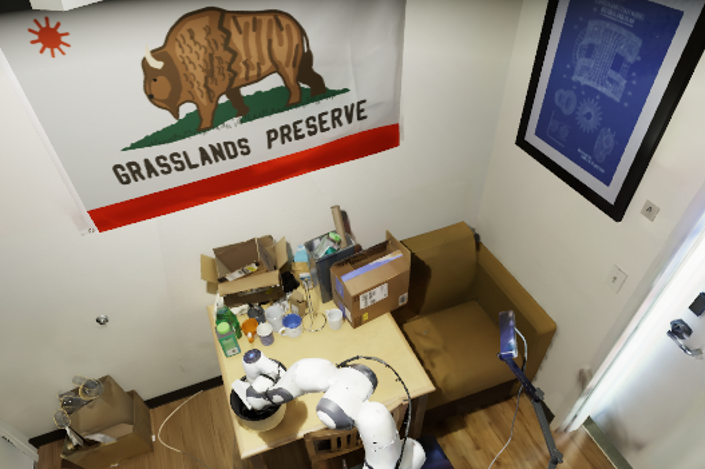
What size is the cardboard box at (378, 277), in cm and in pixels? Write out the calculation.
True size ≈ 46.5 cm
Edges: (335, 305), (410, 258)
Size in the image = √((410 − 335)² + (305 − 258)²) = 89 px
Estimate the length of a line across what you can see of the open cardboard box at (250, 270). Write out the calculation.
True size ≈ 39.1 cm
Edges: (204, 280), (284, 264)
Size in the image = √((284 − 204)² + (280 − 264)²) = 82 px
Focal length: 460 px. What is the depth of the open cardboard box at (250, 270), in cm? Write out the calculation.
Depth = focal length × true size / size in the image = 460 × 39.1 / 82 = 219.3 cm
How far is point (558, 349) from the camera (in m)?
2.38
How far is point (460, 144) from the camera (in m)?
2.32
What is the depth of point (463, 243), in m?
2.59
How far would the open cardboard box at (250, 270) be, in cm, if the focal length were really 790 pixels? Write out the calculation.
Depth = focal length × true size / size in the image = 790 × 39.1 / 82 = 376.7 cm
